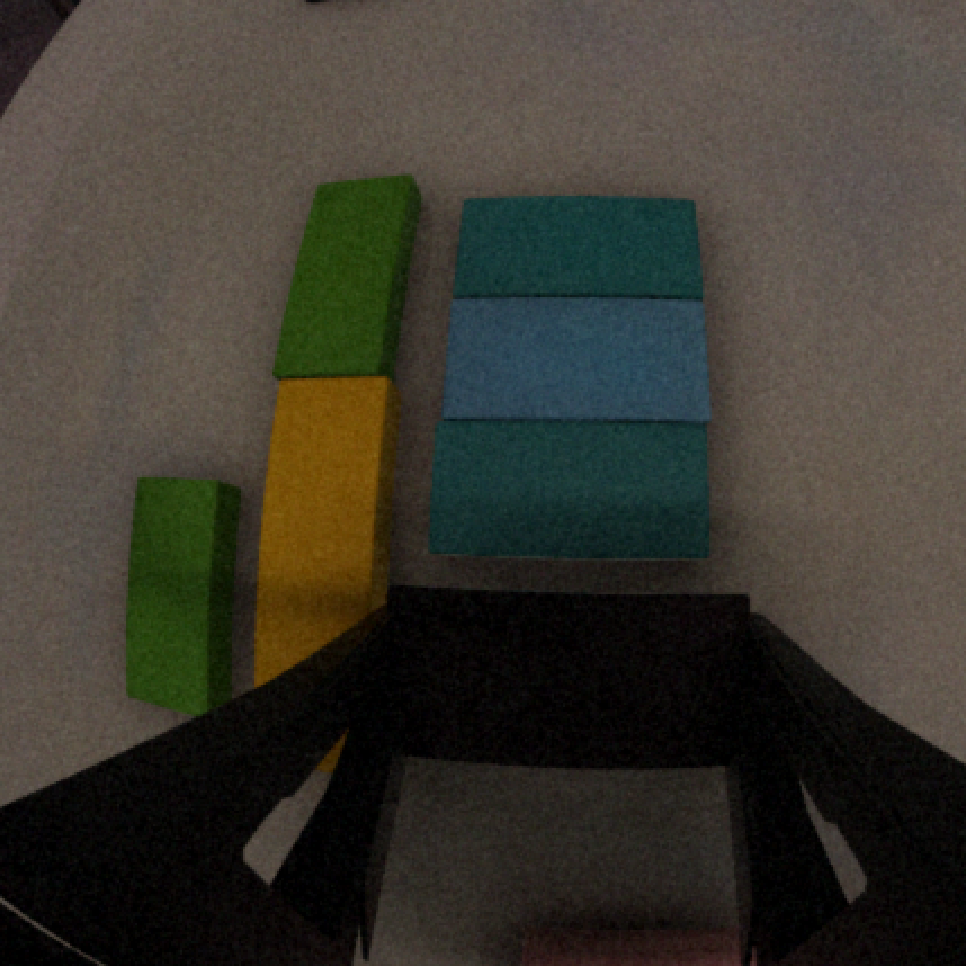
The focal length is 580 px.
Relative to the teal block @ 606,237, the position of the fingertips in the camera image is lower.
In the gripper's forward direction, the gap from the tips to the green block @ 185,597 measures 0.016 metres.
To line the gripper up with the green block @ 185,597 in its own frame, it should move 0.098 metres left and 0.014 metres down.
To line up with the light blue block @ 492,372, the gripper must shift left.
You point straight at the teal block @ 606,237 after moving 0.007 metres right and 0.060 metres up.
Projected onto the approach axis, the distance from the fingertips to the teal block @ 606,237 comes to 0.078 metres.
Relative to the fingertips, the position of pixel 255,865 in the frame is lower.
